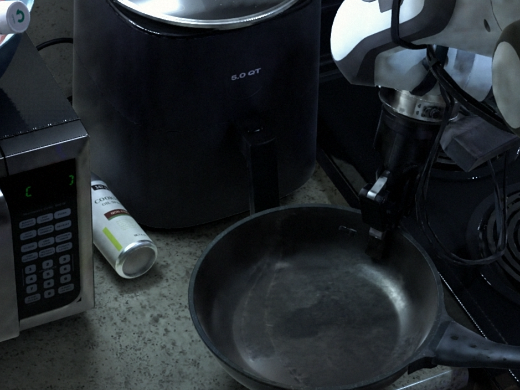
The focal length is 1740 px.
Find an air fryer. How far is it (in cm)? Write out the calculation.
Location: (183, 165)
Opposite edges: (99, 162), (316, 146)
Size in pixels = sqrt((316 - 99)**2 + (162 - 146)**2) = 218 px
Physical size ~ 25.8 cm
Depth = focal length * physical size / size in pixels = 1740 * 25.8 / 218 = 205.9 cm
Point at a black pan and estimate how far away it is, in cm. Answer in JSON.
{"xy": [287, 270], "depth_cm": 193.1}
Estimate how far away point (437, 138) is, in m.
1.721
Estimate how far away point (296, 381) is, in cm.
181.7
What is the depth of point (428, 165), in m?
1.726
